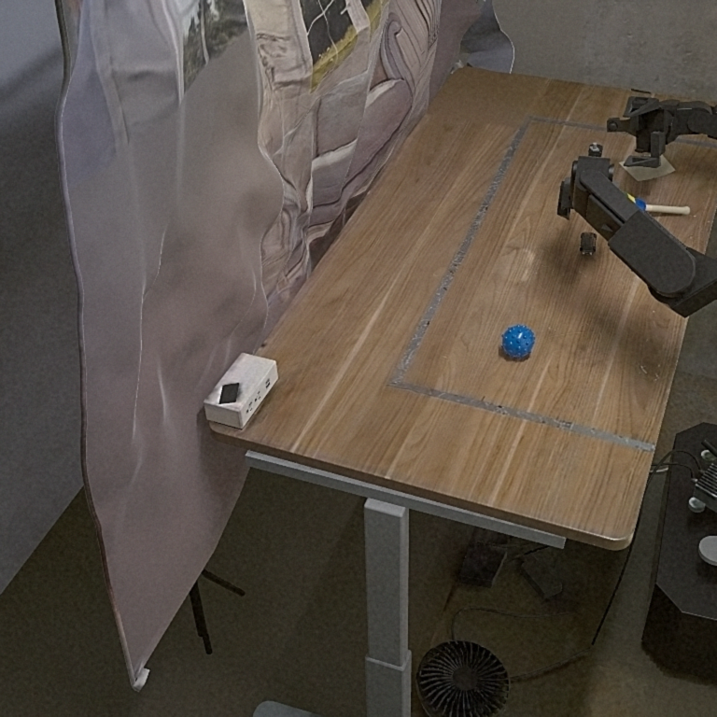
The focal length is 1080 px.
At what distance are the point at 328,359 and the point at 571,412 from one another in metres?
0.450

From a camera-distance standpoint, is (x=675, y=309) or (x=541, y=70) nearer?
(x=675, y=309)

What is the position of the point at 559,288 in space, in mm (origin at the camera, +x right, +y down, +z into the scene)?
(398, -139, 2132)

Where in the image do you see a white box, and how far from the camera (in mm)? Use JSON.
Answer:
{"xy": [246, 375], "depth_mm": 1886}

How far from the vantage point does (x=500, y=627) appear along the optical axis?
2561 millimetres

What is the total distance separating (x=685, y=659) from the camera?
2385mm

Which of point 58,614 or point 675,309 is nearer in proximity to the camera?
point 675,309

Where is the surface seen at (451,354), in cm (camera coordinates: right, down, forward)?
(17.1, -0.8, 198.8)

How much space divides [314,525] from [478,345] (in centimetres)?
99.2

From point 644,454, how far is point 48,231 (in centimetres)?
148.9

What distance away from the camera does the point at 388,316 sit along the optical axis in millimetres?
2076

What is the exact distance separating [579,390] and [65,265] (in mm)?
1354

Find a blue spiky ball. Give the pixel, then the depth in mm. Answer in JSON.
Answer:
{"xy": [520, 342], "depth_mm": 1939}

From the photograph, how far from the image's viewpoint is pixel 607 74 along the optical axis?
277.2cm

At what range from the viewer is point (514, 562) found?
2.707 metres

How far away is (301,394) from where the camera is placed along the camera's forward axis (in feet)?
6.282

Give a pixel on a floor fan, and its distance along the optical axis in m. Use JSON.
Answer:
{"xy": [470, 682], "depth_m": 2.352}

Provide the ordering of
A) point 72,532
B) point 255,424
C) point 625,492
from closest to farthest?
point 625,492, point 255,424, point 72,532

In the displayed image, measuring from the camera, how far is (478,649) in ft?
7.948

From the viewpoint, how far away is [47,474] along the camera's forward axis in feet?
9.046
